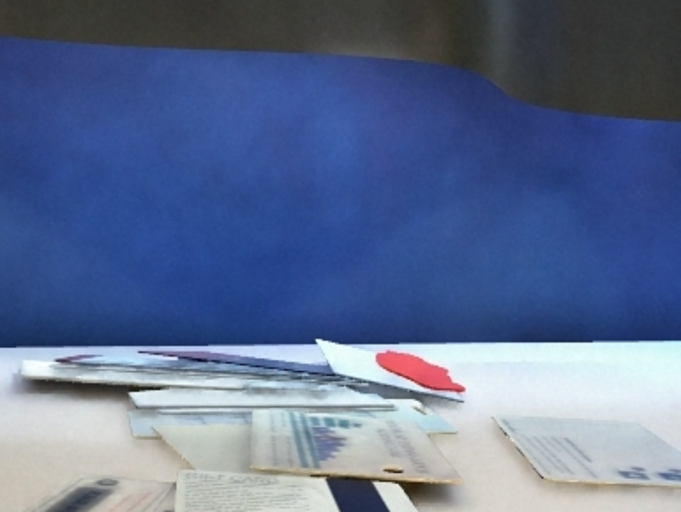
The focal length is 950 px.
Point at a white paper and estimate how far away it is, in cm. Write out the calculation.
Location: (343, 399)
Opposite edges: (130, 399), (380, 399)
Apparent span = 380 - 130 = 250 px
True span ≈ 8.9 cm
Depth = focal length × true span / apparent span = 950 × 8.9 / 250 = 33.8 cm
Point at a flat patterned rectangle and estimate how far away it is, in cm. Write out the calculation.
Location: (346, 435)
Opposite edges: (250, 439), (442, 453)
Apparent span = √((442 - 250)² + (453 - 439)²) = 193 px
True span ≈ 5.6 cm
Depth = focal length × true span / apparent span = 950 × 5.6 / 193 = 27.6 cm
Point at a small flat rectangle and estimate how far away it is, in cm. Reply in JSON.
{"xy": [551, 452], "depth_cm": 29.8}
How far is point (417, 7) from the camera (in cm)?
38.4
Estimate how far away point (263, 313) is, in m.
0.506
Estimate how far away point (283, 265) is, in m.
0.509
